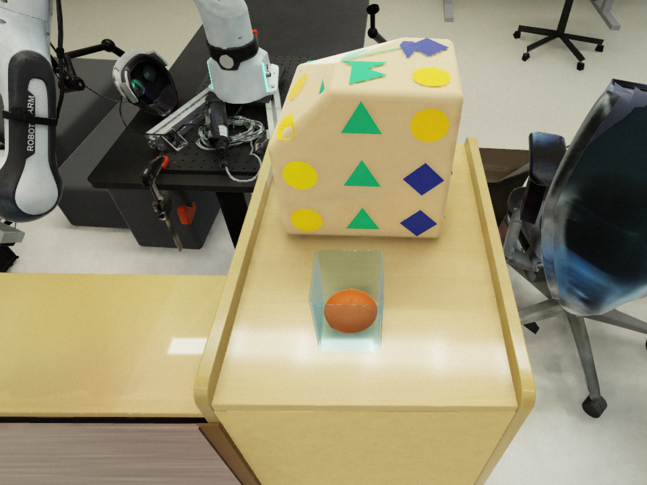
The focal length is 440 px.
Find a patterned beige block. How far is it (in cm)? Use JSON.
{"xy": [366, 137], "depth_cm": 40.4}
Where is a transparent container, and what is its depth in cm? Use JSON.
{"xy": [333, 271], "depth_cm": 40.8}
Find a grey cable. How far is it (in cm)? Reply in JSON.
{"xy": [240, 119], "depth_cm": 115.7}
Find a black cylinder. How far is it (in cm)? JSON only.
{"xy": [213, 110], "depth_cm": 111.6}
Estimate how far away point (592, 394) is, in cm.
135.7
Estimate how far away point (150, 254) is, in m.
1.79
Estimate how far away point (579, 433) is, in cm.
135.7
